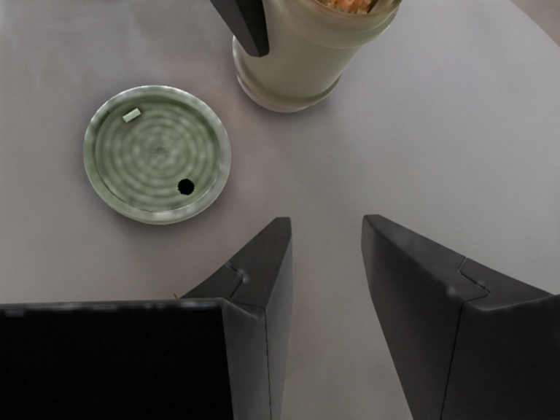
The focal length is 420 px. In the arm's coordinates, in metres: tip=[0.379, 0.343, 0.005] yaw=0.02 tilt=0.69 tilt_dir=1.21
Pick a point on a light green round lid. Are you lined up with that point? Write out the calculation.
Light green round lid: pixel (153, 177)
Where the gripper would land if lowered vertically: (267, 256)
Gap right in the image ≈ -0.045 m
Gap up in the image ≈ 0.027 m
Image right, in the arm's axes = (cos(yaw), sin(yaw)) = (cos(0.02), sin(0.02)) = (1.000, 0.020)
Image up, in the arm's axes = (-sin(yaw), cos(yaw)) = (-0.020, 1.000)
Move = gap right * image right + gap up * image up = -0.045 * (1.000, 0.020) + 0.027 * (-0.020, 1.000) = (-0.046, 0.026) m
Target = tip + move = (0.379, 0.343) + (-0.046, 0.026) = (0.333, 0.369) m
Distance to move = sqrt((-0.046)^2 + 0.026^2) = 0.053 m
Lined up (within 0.02 m)? 0.053 >= 0.02, so no
